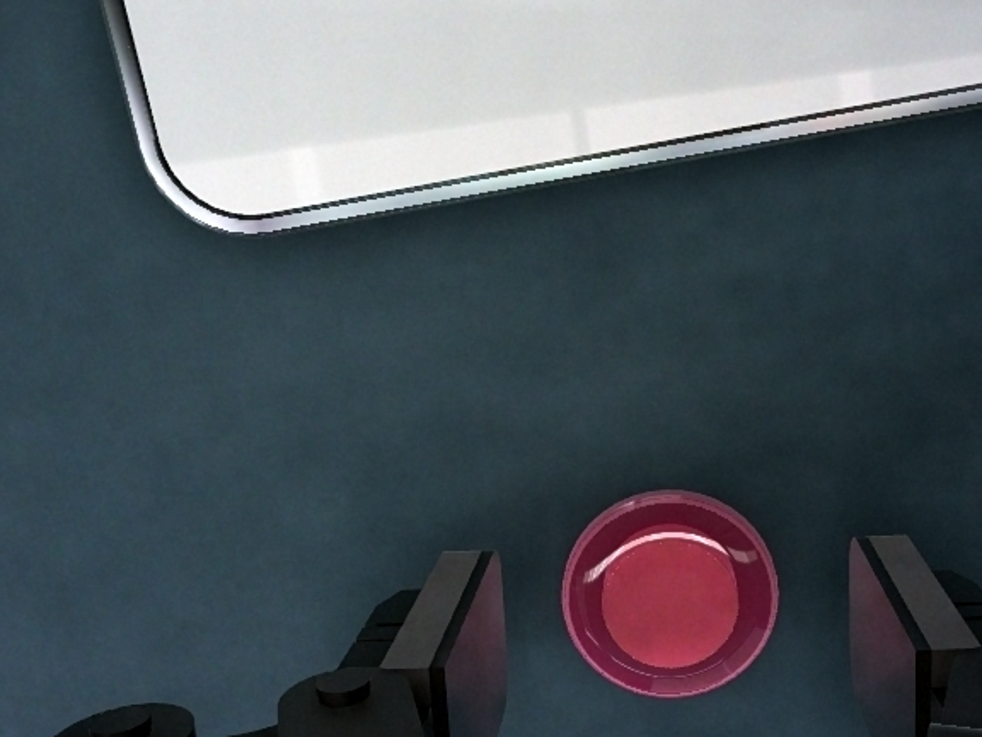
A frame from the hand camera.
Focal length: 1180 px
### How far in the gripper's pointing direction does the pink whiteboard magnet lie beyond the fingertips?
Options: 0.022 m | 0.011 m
0.011 m

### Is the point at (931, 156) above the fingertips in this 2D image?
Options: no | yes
yes

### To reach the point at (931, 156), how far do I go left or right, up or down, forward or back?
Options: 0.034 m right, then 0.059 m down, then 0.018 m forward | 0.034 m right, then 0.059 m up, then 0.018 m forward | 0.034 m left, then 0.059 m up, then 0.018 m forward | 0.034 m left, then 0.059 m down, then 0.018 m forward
0.034 m right, then 0.059 m up, then 0.018 m forward

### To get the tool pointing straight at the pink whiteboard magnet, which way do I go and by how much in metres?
0.002 m left, then 0.006 m up

